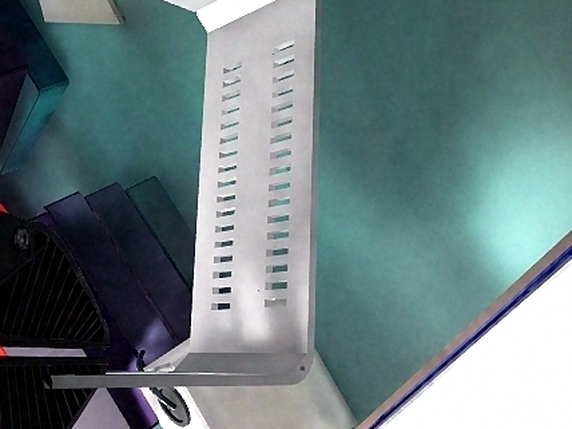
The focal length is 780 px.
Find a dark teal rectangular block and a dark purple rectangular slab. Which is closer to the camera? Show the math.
Dark teal rectangular block: pixel (22, 127), depth ≈ 51.7 cm
Dark purple rectangular slab: pixel (140, 238), depth ≈ 44.5 cm
Compare the depths: 44.5 < 51.7
Answer: dark purple rectangular slab
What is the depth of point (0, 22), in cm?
48.3
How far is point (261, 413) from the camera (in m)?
0.395
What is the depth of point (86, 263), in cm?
42.3
